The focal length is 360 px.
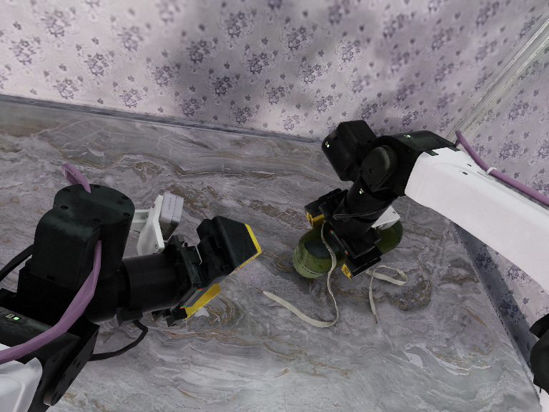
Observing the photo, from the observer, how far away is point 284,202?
0.733 metres

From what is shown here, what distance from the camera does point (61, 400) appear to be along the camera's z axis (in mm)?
435

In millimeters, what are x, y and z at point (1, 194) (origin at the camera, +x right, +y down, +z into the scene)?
(-427, -18, 567)

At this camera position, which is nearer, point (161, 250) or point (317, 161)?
point (161, 250)

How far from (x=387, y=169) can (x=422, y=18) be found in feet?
1.482

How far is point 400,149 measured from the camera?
39.7cm

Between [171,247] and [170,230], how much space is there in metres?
0.039

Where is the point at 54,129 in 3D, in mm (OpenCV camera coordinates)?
(-408, -143, 673)

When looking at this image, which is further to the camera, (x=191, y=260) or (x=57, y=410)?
(x=57, y=410)

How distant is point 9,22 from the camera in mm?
591

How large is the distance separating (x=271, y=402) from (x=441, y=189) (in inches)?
14.26

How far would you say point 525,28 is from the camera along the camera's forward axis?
28.98 inches

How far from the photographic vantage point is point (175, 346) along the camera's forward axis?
50.8cm

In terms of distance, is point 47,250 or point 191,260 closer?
point 47,250

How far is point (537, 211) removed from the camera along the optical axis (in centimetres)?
31.2

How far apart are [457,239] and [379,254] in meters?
0.354

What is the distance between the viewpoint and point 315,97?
2.617 ft

